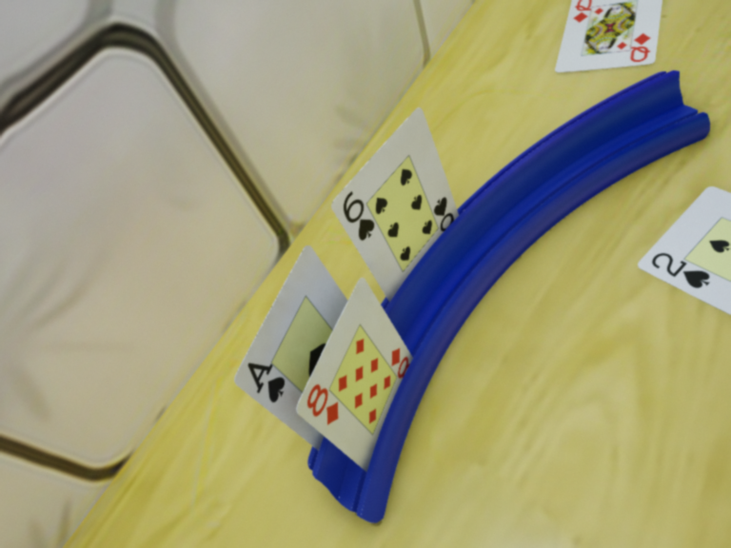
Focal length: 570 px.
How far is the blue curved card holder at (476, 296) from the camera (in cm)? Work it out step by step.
Physical size: about 28.5 cm
Opposite edges: (319, 482), (667, 72)
Apparent size = sqrt((667 - 319)^2 + (482 - 72)^2) = 538 px
Distance = focal length * physical size / apparent size = 570 * 28.5 / 538 = 30.2 cm
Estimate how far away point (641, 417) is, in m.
0.255
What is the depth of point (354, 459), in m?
0.265
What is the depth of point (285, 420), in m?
0.238
